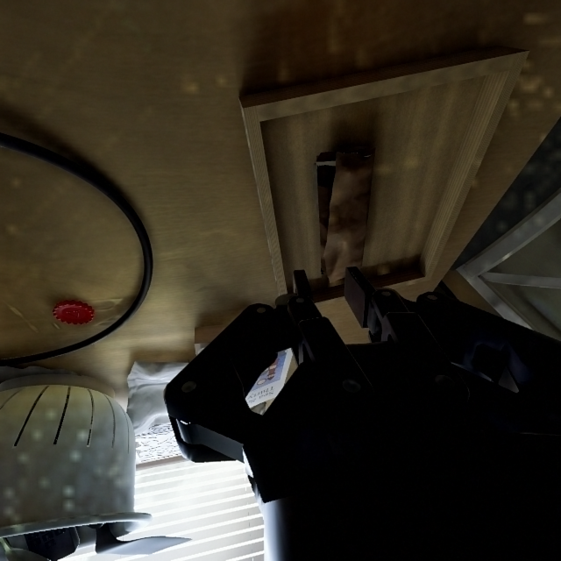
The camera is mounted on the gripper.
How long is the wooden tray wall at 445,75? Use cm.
15.3 cm.

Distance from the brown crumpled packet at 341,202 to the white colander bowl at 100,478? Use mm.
349 mm.

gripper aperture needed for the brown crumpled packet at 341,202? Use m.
0.042 m.

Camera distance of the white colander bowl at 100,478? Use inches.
10.7 in.

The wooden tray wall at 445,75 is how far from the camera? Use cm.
15.7 cm.

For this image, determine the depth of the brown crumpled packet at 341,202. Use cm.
20.5 cm.

